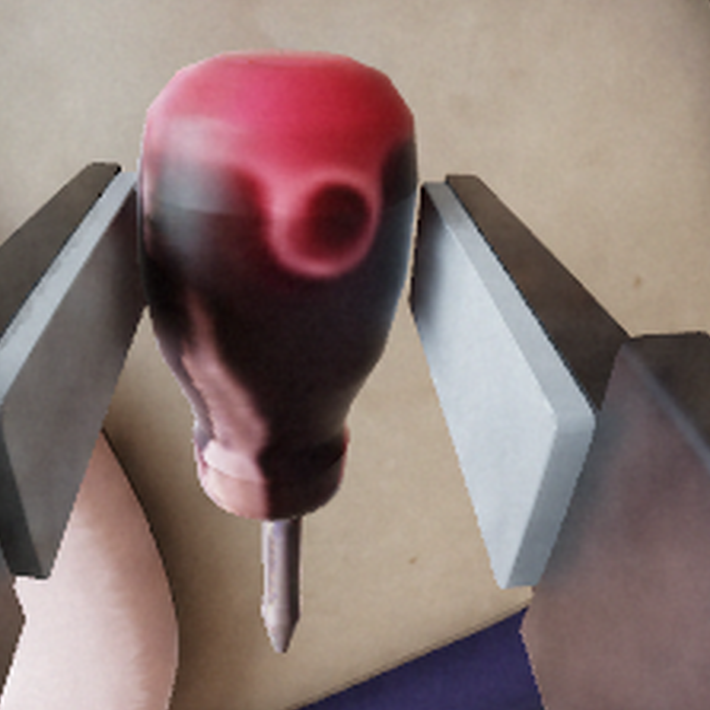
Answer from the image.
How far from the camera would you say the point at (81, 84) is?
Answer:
approximately 13.6 cm
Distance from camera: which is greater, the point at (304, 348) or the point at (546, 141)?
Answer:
the point at (546, 141)
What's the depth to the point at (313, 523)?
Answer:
approximately 18.5 cm
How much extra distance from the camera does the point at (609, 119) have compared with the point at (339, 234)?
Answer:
approximately 8.4 cm
